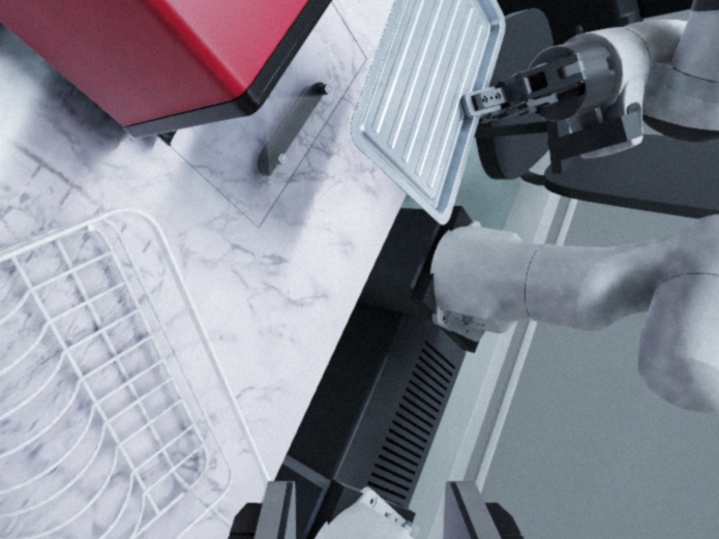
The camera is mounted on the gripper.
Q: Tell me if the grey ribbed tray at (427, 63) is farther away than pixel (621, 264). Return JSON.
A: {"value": false}
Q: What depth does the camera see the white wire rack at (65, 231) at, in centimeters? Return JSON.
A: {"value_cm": 29.8}
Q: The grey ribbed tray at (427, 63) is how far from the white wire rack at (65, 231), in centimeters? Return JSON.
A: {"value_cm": 30.1}
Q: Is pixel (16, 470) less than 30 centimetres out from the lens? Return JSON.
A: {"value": false}
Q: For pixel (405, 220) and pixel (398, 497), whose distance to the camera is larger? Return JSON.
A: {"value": "pixel (398, 497)"}
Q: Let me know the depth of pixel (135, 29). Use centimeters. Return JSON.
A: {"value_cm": 25.8}
